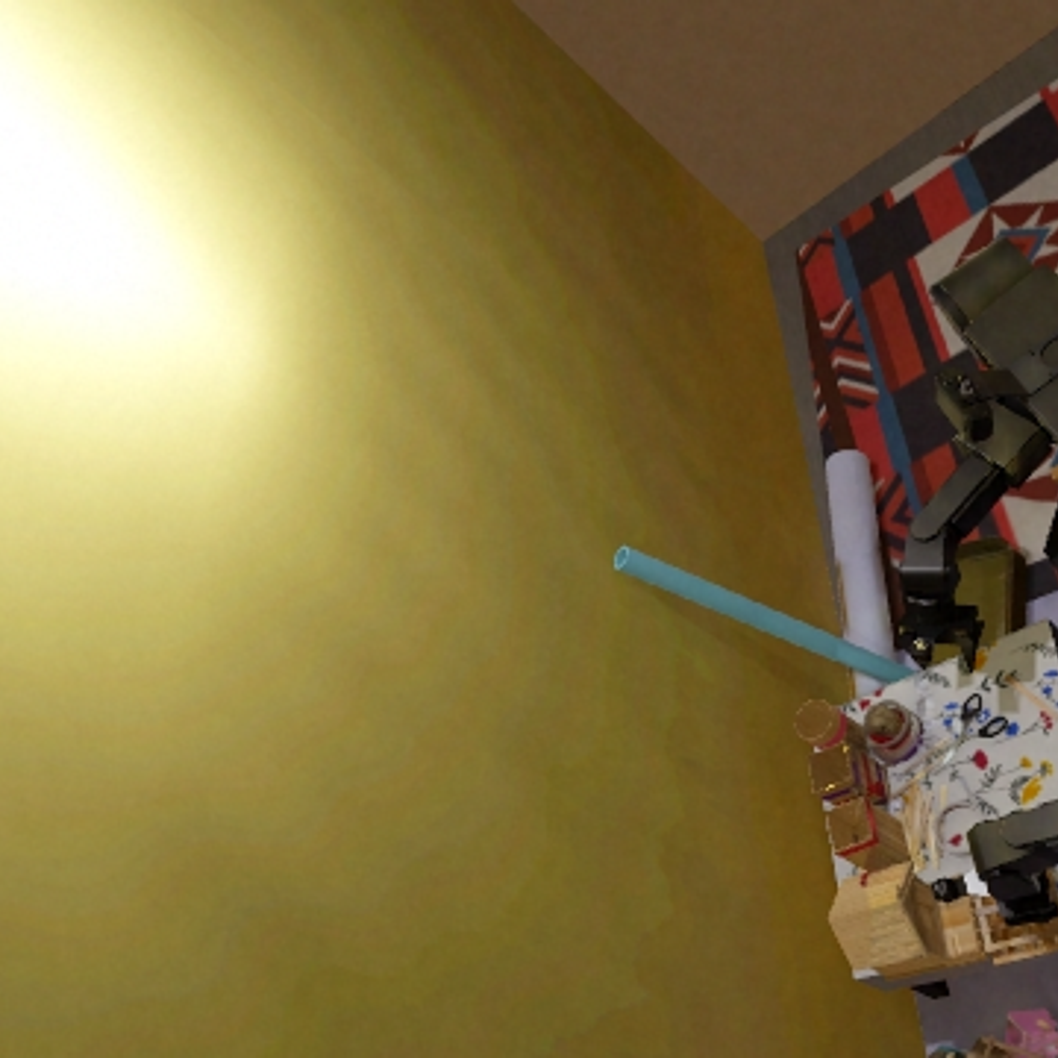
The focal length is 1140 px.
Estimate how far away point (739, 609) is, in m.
1.861
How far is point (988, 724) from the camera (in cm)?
175.2
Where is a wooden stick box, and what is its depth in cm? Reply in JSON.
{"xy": [865, 850], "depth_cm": 171.8}
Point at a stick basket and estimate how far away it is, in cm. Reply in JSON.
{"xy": [833, 765], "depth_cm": 187.2}
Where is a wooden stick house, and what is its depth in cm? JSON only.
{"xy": [903, 906], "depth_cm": 158.3}
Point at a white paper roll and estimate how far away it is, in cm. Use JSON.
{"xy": [856, 509], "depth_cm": 231.7}
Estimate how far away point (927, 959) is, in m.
1.575
